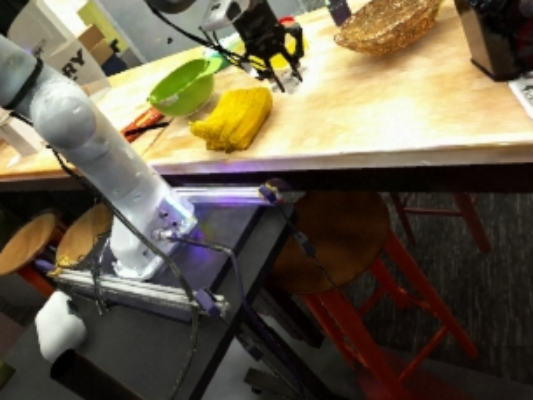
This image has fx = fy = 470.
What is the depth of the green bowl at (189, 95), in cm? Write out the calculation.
True span ~ 20.2 cm
Edges: (162, 113), (218, 57)
Apparent span = sqrt((218 - 162)**2 + (113 - 57)**2) = 79 px
Distance from the camera = focal length * true span / apparent span = 470 * 20.2 / 79 = 120.2 cm
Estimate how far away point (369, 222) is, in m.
1.08
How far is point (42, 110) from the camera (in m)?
0.77
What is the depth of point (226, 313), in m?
0.81
